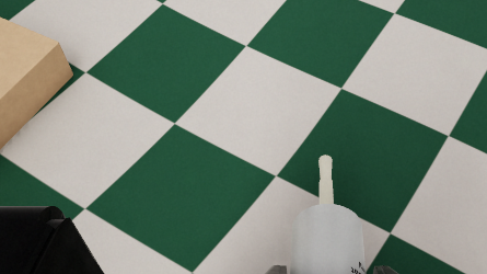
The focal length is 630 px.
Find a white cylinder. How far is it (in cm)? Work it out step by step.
Position in the image: (317, 229)
Opposite edges: (291, 262), (365, 262)
Size in pixels = 365 - 291 = 74 px
Real size: about 1.5 cm
Depth = focal length * real size / size in pixels = 630 * 1.5 / 74 = 12.8 cm
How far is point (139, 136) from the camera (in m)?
0.19
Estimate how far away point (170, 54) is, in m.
0.21
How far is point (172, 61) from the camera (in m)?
0.20
